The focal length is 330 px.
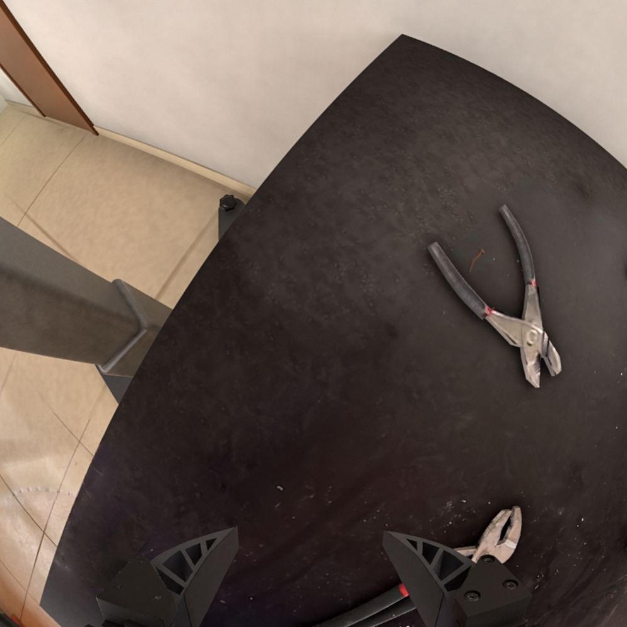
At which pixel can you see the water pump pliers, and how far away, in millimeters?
(352, 622), 183 millimeters

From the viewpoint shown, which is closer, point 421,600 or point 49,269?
point 421,600

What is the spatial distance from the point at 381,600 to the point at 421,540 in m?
0.139

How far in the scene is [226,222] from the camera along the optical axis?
1110 millimetres

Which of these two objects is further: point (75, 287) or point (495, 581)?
point (75, 287)

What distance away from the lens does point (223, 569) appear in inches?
4.73

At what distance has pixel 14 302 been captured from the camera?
0.216m

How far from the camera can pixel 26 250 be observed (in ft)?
0.776

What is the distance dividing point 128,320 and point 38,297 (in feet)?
0.555

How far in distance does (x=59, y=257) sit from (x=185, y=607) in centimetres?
39.2

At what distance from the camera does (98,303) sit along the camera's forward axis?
1.116 feet

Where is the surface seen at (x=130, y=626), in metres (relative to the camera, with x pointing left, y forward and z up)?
(0.056, 0.056, -0.097)

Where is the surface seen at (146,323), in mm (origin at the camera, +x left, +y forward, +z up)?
(251, 444, -15)

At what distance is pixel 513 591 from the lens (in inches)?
2.55

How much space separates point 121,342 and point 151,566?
407mm

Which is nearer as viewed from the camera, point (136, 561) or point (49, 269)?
point (136, 561)

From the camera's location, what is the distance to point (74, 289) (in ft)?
0.977

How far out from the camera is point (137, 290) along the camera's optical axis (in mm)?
513

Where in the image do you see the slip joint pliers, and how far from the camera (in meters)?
(533, 339), 0.233 meters
